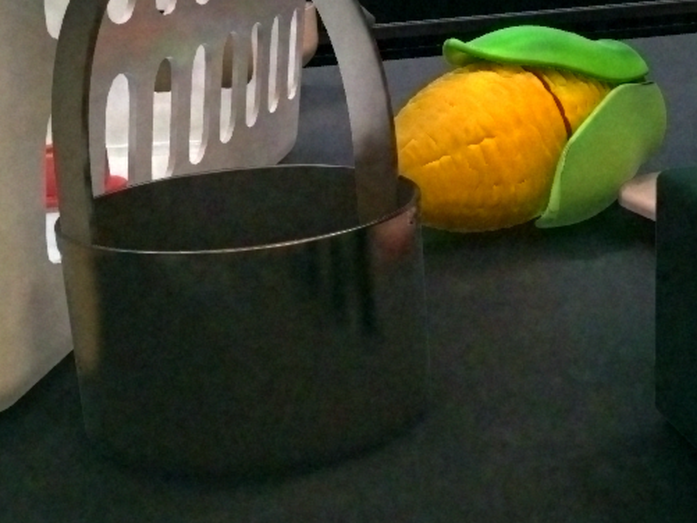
<question>From the camera, how far is the husk leaf located at <637, 125>? Measure in centimeters.</question>
<answer>26.3</answer>
<question>Let me know whether the surface at <39, 36> is farther from the camera than 40 cm. Yes or no?</question>
<answer>No</answer>
<question>Tell me the distance from the camera to the surface at <202, 56>. Measure in centimeters.</question>
<answer>38.5</answer>
<question>What's the z-distance of the surface at <361, 145> from the camera? Measure in centimeters.</question>
<answer>19.3</answer>
<question>What's the additional depth of the surface at <184, 189> compared with the surface at <24, 494>? Measure in centimeters.</question>
<answer>3.9</answer>
<question>How far from the surface at <195, 253> is the husk leaf located at <637, 125>? Measure in centimeters.</question>
<answer>14.5</answer>
<question>If you stretched a string from the surface at <24, 494> straight to the surface at <361, 145>, how long would it be? Measure in centimeters.</question>
<answer>7.6</answer>
